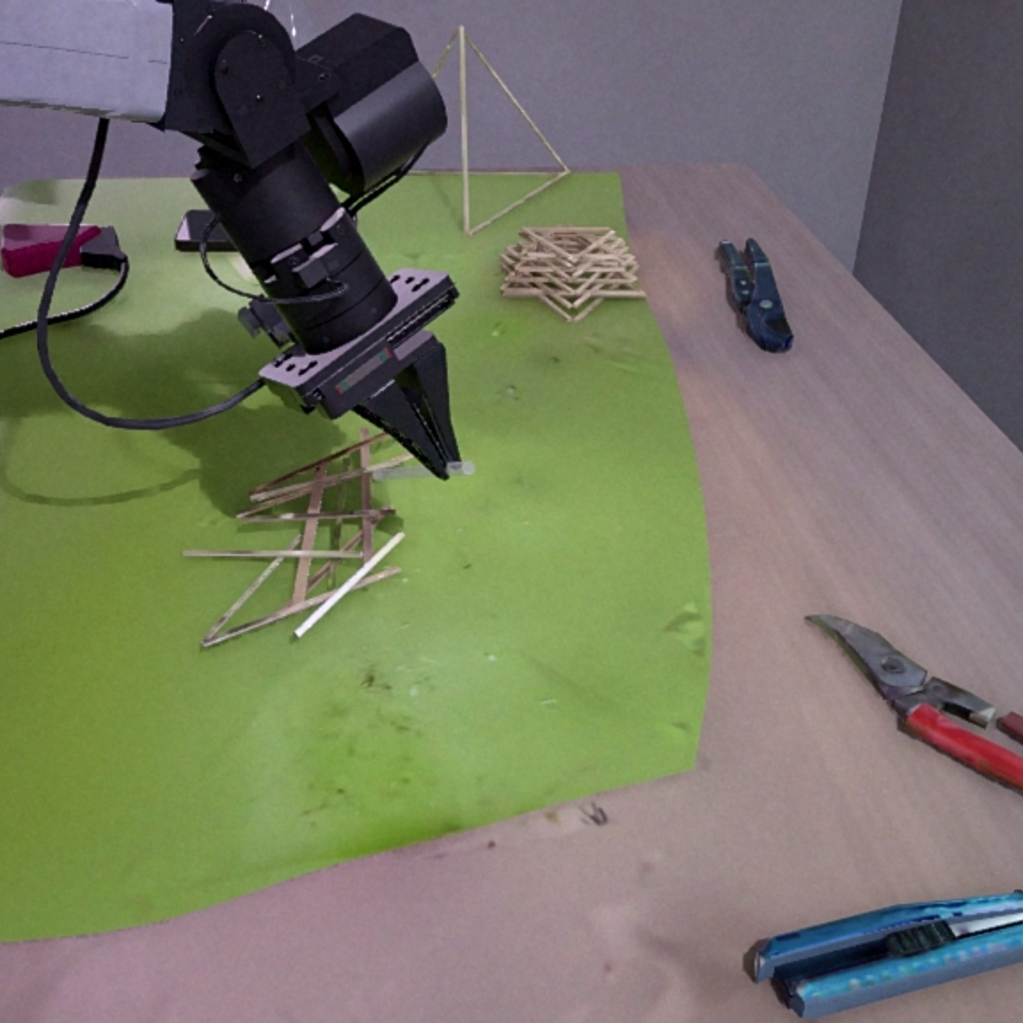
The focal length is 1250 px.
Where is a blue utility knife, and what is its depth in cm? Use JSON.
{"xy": [890, 967], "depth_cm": 53.9}
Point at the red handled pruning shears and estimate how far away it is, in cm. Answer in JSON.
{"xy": [936, 729], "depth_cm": 66.6}
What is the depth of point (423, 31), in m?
2.249
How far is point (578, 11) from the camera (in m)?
2.270
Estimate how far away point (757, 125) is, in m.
2.443
